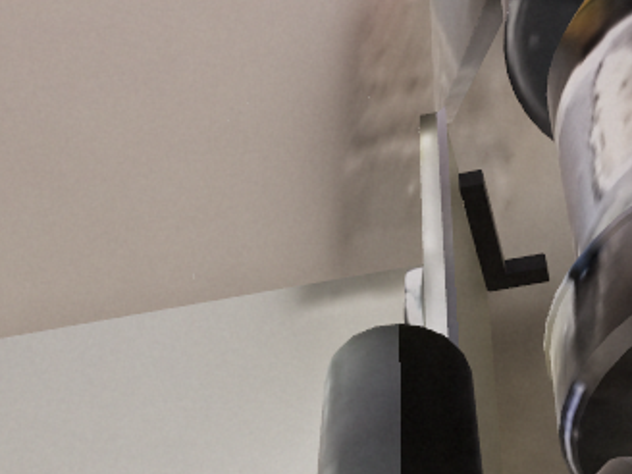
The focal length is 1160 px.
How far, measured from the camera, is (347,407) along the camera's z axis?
138 millimetres

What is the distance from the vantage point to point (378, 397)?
13.6 centimetres

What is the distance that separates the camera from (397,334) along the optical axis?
0.144 metres

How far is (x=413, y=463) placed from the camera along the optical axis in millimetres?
128

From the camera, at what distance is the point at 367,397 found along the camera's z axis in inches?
5.39

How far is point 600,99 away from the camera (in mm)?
459

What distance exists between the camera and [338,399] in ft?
0.461
